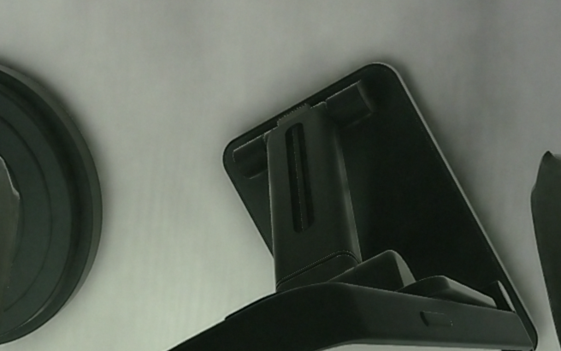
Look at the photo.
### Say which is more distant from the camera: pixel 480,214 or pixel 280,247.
pixel 480,214

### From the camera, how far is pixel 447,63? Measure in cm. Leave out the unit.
32.1

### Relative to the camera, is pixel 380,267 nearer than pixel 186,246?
yes

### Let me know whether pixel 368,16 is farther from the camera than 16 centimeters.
yes

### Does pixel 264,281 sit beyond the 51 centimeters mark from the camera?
no

